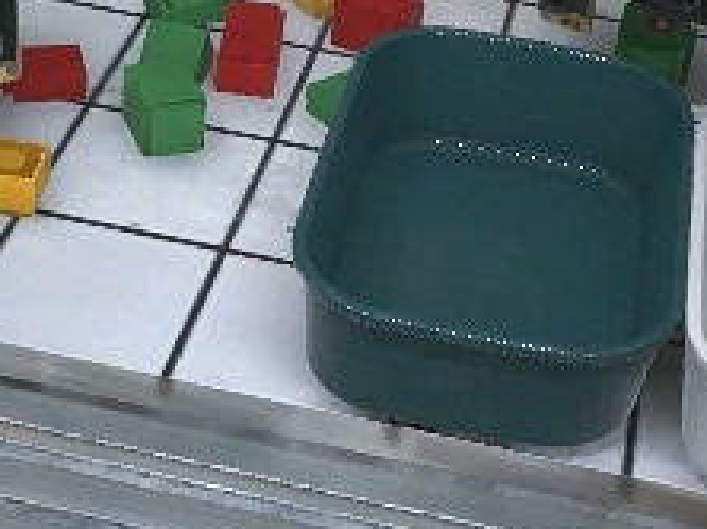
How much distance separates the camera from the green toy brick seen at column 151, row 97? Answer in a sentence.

Along the camera's viewing axis, the green toy brick seen at column 151, row 97 is 0.869 metres out.

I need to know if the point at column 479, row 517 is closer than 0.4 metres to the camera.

No

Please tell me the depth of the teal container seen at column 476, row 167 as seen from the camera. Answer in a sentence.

From the look of it, the teal container seen at column 476, row 167 is 0.897 metres from the camera.

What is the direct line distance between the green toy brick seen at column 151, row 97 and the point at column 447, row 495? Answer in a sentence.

Taking depth into account, the green toy brick seen at column 151, row 97 and the point at column 447, row 495 are 0.264 metres apart.

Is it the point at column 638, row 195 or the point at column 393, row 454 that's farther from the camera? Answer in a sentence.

For the point at column 638, row 195 versus the point at column 393, row 454, the deeper object is the point at column 638, row 195.

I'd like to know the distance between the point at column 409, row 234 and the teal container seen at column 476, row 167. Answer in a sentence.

The point at column 409, row 234 and the teal container seen at column 476, row 167 sit about 0.073 metres from each other.

